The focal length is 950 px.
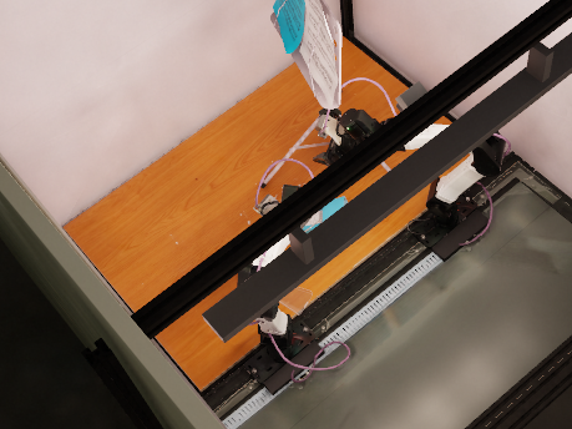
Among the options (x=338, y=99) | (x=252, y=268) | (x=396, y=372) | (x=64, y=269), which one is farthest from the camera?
(x=396, y=372)

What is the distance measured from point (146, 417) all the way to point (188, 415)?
48.3 cm

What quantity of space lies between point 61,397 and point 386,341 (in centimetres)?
140.9

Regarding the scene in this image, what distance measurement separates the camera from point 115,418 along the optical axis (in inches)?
131.74

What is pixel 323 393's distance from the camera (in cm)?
250.6

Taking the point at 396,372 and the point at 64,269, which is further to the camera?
the point at 396,372

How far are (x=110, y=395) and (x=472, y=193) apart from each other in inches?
59.22

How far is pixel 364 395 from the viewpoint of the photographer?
249.0cm

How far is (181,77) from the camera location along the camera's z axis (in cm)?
282.6

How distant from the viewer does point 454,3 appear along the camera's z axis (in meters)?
2.614

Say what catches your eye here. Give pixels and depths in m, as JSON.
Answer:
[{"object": "white sheet music", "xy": [323, 75], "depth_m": 2.379}, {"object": "blue sheet music", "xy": [286, 15], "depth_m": 2.519}]

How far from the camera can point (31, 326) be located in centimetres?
358.1

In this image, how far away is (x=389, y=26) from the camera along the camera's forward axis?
299.3 cm

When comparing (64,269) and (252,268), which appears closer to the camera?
(64,269)

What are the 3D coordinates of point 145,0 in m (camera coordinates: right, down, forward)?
(-0.373, -0.566, 2.527)

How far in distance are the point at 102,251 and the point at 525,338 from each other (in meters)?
1.235

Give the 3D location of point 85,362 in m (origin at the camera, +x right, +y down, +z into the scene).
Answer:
(-0.735, 0.541, 3.476)

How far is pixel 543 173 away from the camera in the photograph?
2.774 metres
